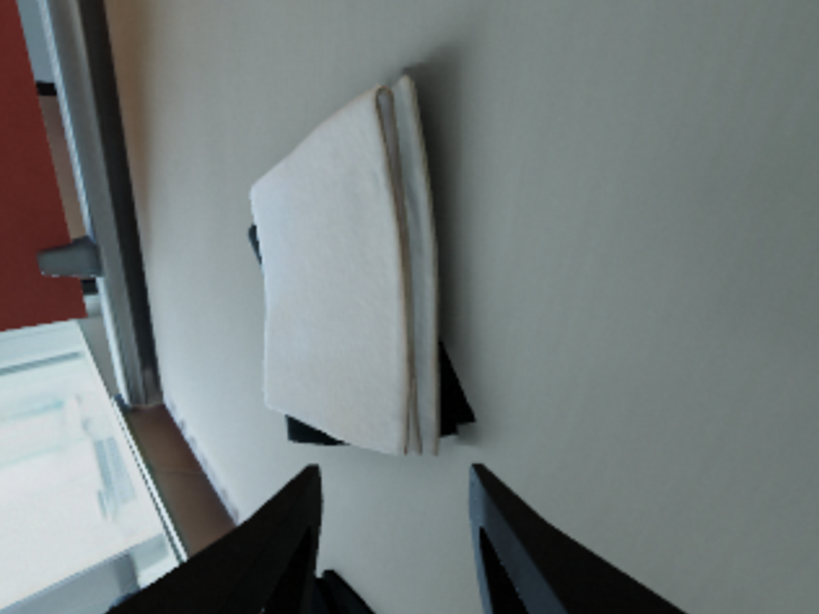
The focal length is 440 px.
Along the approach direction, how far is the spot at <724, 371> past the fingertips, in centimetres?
2.0
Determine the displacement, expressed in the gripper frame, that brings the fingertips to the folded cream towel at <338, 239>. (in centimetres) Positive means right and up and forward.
(-2.8, 4.0, 12.3)
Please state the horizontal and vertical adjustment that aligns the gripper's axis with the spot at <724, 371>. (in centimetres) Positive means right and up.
(9.2, 2.2)
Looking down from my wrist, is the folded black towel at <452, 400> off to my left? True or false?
false
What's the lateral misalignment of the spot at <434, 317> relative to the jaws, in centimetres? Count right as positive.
1.7
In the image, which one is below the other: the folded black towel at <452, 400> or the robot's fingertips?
the robot's fingertips
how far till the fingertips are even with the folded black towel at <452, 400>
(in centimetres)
8.9
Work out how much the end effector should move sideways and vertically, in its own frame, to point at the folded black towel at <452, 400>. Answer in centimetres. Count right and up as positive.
(2.7, -3.0)
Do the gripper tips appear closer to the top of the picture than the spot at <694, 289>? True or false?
false
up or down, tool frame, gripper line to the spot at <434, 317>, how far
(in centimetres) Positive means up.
1.1
